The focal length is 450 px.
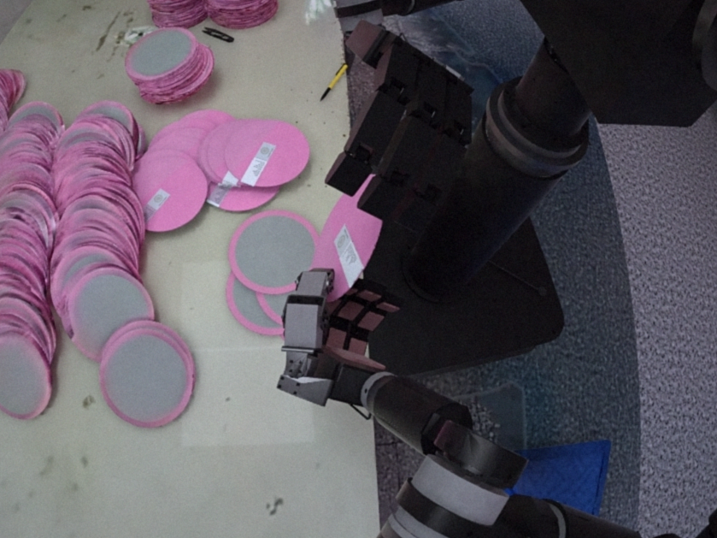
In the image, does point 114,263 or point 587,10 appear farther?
point 114,263

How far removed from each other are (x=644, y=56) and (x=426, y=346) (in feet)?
2.915

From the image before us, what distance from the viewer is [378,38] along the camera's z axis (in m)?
0.388

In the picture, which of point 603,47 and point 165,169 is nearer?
point 603,47

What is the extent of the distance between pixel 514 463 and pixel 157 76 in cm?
89.2

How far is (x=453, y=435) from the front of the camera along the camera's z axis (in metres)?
0.285

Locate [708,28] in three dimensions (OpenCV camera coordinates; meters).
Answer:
(0.267, -0.179, 0.231)

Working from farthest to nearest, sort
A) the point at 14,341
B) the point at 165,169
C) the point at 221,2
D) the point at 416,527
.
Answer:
the point at 221,2 > the point at 165,169 > the point at 14,341 > the point at 416,527

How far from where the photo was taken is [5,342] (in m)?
0.611

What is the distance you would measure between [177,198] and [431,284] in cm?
63.5

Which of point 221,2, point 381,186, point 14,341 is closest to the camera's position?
point 381,186

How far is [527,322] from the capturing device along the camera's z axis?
3.844ft

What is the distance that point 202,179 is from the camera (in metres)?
0.797

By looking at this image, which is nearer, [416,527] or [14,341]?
[416,527]

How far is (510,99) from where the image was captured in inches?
24.04

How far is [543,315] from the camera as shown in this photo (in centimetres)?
118.5

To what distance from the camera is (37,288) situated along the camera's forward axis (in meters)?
0.648

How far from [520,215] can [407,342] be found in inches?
18.85

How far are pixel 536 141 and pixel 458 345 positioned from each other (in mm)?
656

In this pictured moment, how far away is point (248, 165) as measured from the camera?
0.812m

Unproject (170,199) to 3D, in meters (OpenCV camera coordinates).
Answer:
(-0.348, -0.127, 0.773)

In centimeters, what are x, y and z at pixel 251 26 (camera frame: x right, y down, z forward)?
(-27.4, -62.5, 101.5)

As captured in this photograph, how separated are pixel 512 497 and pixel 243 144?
0.753 m
